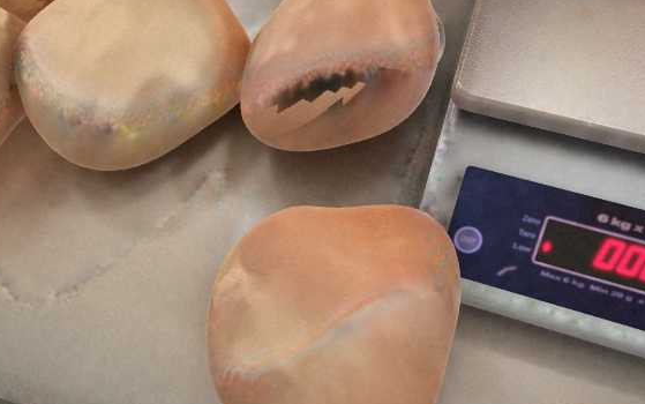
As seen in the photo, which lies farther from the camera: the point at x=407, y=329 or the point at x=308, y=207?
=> The point at x=308, y=207
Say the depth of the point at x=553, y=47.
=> 30.2 centimetres
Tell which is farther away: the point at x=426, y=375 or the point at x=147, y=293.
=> The point at x=147, y=293
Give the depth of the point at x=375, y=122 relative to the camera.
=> 34.8 centimetres
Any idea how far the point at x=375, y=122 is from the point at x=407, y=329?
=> 13.7 centimetres
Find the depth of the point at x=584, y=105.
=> 28.8 centimetres
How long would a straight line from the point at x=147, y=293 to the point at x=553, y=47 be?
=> 28.1 centimetres
